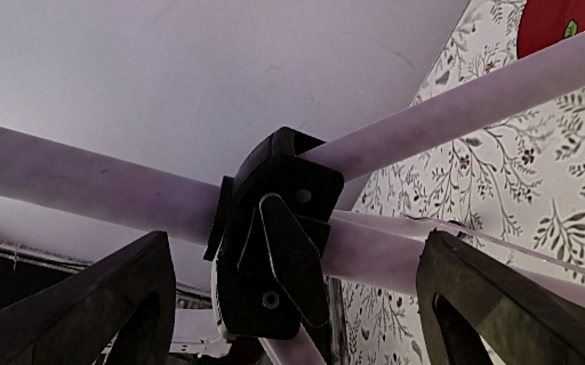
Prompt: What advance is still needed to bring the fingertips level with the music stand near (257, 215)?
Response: 0.014 metres.

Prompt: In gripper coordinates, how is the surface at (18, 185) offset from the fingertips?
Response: 0.074 metres left, then 0.008 metres up, then 0.019 metres forward.

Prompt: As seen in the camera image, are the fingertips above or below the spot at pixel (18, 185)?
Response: Below.

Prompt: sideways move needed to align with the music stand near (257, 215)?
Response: 0.010 metres left.

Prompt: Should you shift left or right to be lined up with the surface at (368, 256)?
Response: Right.

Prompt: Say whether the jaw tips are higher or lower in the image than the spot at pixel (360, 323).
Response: Higher.

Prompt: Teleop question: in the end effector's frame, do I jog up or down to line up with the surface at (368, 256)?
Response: Down.

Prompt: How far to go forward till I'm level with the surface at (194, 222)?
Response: 0.020 metres.

